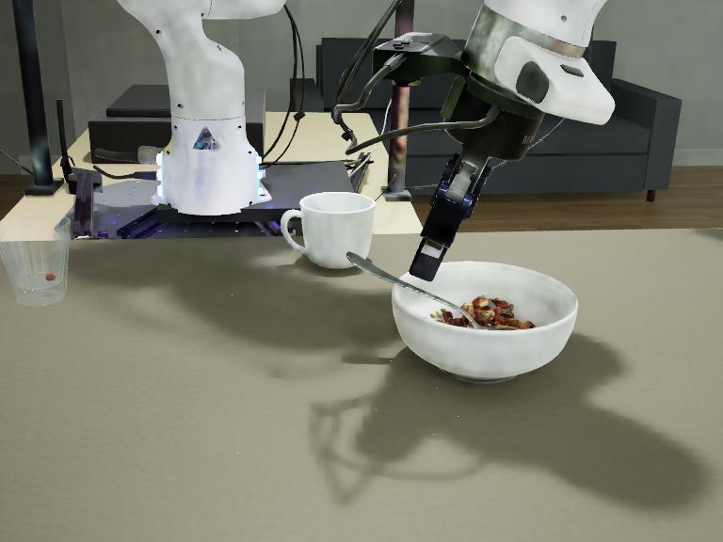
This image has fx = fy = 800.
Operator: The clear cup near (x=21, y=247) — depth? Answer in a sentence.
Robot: Looking through the camera, the clear cup near (x=21, y=247) is about 80.2 cm away.
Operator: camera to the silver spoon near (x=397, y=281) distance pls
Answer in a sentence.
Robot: The depth of the silver spoon near (x=397, y=281) is 72.6 cm.
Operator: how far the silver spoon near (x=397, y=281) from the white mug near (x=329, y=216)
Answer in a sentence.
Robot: From the silver spoon near (x=397, y=281) to the white mug near (x=329, y=216) it is 21.9 cm.
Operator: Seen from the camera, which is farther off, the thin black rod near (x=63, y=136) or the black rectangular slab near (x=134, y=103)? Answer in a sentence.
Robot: Depth comparison of the thin black rod near (x=63, y=136) and the black rectangular slab near (x=134, y=103): the farther is the black rectangular slab.
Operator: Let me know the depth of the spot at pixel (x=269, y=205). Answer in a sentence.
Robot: Relative to the camera, the spot at pixel (x=269, y=205) sits at a depth of 123.8 cm.
